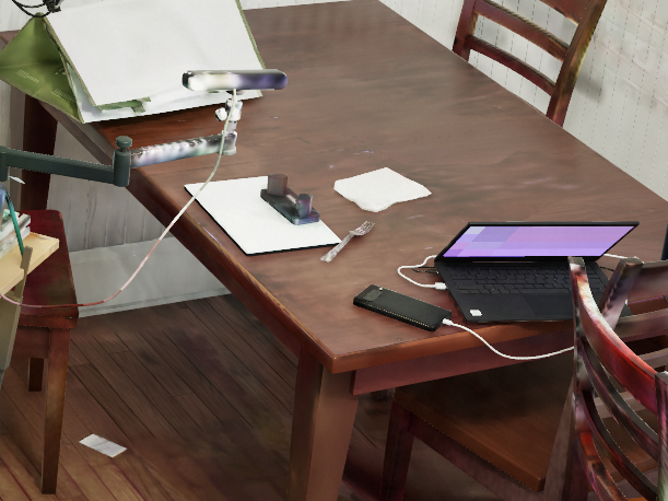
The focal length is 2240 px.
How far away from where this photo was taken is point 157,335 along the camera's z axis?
17.776ft

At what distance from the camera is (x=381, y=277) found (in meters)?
4.154

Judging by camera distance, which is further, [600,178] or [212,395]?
[212,395]

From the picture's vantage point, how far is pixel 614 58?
223.14 inches

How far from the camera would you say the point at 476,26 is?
18.706 ft

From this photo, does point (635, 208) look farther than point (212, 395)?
No

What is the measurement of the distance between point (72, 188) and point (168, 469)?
794mm

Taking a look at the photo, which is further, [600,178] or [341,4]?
[341,4]

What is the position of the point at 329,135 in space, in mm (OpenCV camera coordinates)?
(-9, -242, 4710)

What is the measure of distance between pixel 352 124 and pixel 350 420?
0.944 metres

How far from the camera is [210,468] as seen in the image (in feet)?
16.124

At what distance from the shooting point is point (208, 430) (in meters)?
5.055

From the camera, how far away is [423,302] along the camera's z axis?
4055 mm

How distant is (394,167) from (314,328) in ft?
2.417

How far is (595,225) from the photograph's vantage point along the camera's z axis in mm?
4068

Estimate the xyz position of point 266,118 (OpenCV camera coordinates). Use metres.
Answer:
(-0.143, -0.279, 4.749)

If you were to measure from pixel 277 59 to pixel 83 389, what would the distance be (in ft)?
2.880
